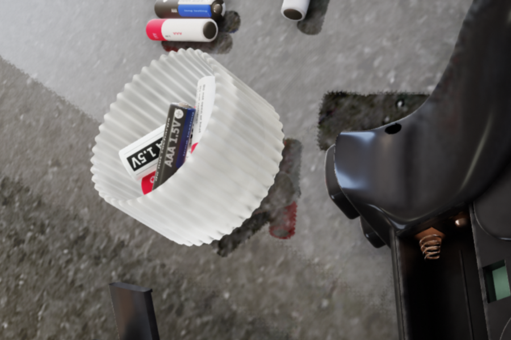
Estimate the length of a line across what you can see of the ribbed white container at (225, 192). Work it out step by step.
True size ≈ 6.5 cm
Edges: (135, 218), (242, 81)
Apparent size = √((242 − 135)² + (218 − 81)²) = 174 px
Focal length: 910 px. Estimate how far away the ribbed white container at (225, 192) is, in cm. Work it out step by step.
Depth = focal length × true size / apparent size = 910 × 6.5 / 174 = 34.0 cm
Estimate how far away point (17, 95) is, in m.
0.530
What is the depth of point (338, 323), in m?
0.294
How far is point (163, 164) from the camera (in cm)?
34.7
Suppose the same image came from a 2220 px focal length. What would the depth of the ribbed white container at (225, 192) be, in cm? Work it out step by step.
Depth = focal length × true size / apparent size = 2220 × 6.5 / 174 = 82.9 cm
